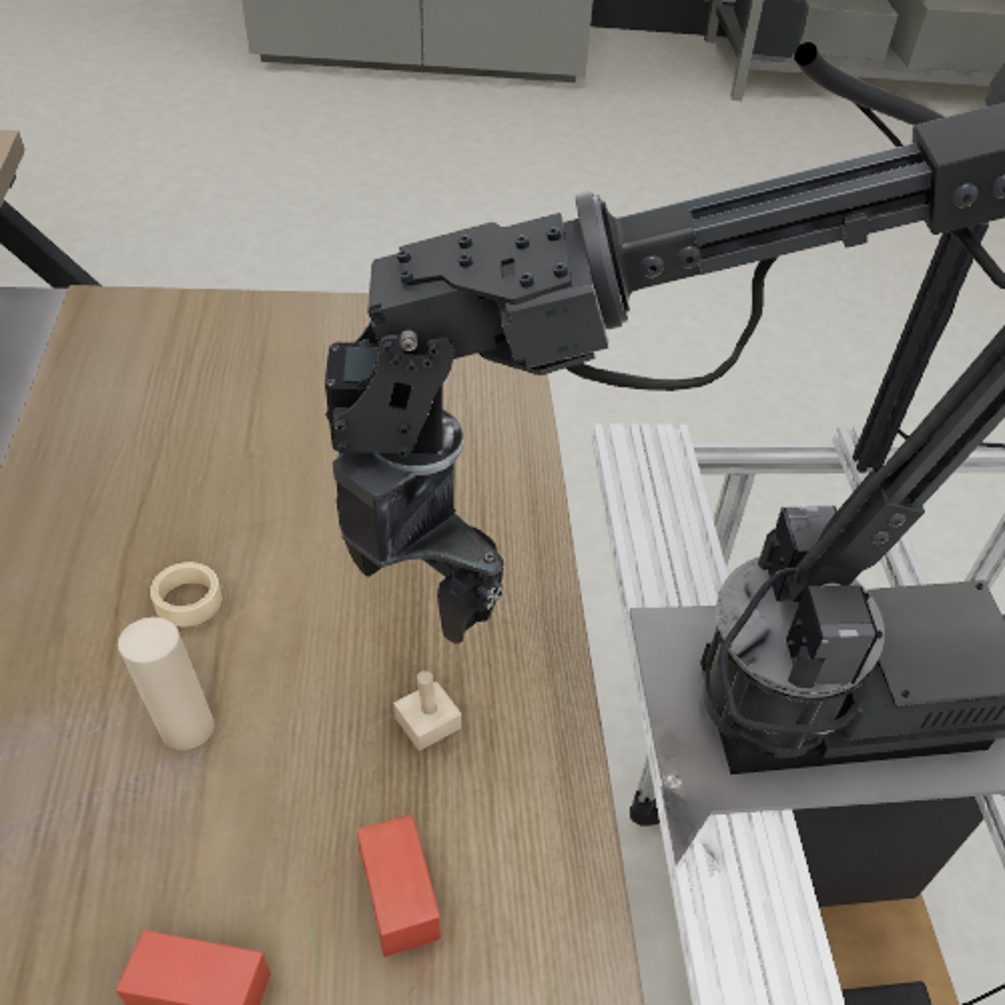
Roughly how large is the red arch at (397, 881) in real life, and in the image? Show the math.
Physical span ≈ 6.7 cm
Opposite edges: (383, 822), (414, 948)
Span in pixels = sqrt((414 - 383)^2 + (948 - 822)^2) = 130 px
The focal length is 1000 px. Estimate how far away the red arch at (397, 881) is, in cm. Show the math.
Depth = focal length * physical span / span in pixels = 1000 * 6.7 / 130 = 51.5 cm
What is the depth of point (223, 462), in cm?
74.1
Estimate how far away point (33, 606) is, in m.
0.638
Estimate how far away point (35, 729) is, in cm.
58.4
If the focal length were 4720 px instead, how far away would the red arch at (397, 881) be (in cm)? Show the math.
Depth = focal length * physical span / span in pixels = 4720 * 6.7 / 130 = 243.3 cm
